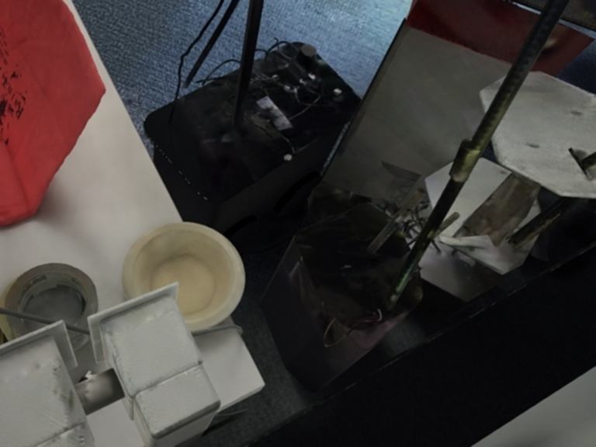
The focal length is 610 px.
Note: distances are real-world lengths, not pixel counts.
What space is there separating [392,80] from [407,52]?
0.085 metres

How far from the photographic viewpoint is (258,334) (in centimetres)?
160.0

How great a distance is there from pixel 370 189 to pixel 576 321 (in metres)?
0.804

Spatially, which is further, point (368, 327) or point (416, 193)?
point (368, 327)

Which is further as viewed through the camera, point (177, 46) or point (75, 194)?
point (177, 46)

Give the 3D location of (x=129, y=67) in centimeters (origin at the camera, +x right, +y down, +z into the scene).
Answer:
(-52.9, -49.0, 189.6)

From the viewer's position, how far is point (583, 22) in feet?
3.401

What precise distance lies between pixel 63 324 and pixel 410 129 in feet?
3.687

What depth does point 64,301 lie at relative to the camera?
79.1cm

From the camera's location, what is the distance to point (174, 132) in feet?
4.430

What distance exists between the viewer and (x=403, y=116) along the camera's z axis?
1381 mm

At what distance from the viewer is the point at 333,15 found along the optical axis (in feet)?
7.290

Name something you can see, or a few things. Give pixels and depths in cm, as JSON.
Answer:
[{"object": "grey duct tape roll", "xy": [21, 289], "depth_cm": 71.3}]

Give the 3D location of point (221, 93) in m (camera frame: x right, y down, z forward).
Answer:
(-0.181, -0.307, 1.431)

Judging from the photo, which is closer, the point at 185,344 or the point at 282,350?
the point at 185,344

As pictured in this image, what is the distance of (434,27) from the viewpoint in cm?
115.2

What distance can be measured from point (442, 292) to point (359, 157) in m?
0.456

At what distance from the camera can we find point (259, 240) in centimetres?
169.3
